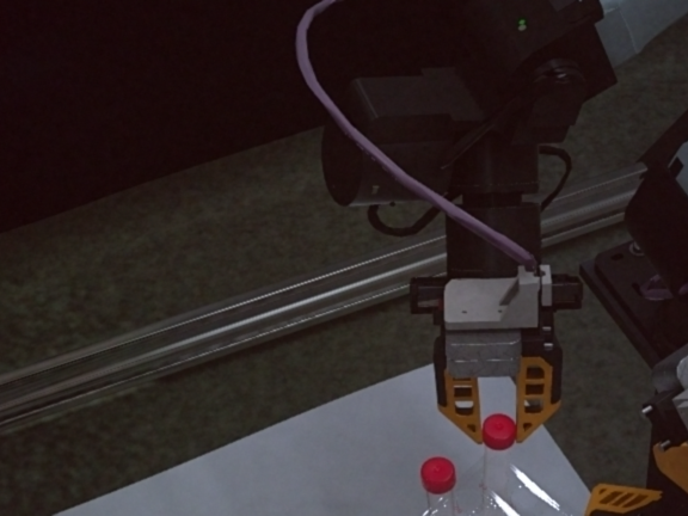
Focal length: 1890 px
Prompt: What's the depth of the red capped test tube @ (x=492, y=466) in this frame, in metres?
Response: Around 1.16m.

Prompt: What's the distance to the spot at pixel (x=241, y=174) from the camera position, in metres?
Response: Its depth is about 2.38m.

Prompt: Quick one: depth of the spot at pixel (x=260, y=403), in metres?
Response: I'd say 2.12m.

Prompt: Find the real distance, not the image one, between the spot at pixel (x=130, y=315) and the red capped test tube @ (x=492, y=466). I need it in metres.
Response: It comes to 1.11m.

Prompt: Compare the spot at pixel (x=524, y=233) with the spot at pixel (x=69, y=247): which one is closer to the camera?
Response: Looks like the spot at pixel (x=524, y=233).

